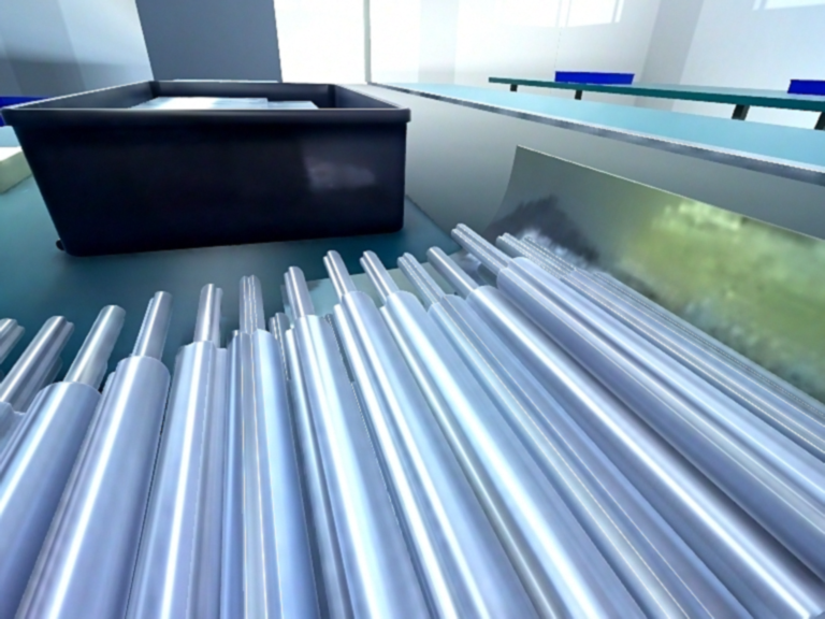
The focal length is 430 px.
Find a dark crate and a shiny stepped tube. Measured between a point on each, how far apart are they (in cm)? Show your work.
Dark crate: pixel (138, 193), depth ≈ 19.2 cm
Shiny stepped tube: pixel (134, 392), depth ≈ 8.7 cm
Offset across the image ≈ 9.5 cm
Depth offset = 19.2 − 8.7 = 10.5 cm
Distance = √(offset across the image² + depth offset²) = √(9.5² + 10.5²) = 14.2 cm
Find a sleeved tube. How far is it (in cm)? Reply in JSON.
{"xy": [371, 546], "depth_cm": 5.8}
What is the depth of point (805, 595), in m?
0.052
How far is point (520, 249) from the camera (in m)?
0.143
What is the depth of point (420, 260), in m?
0.206
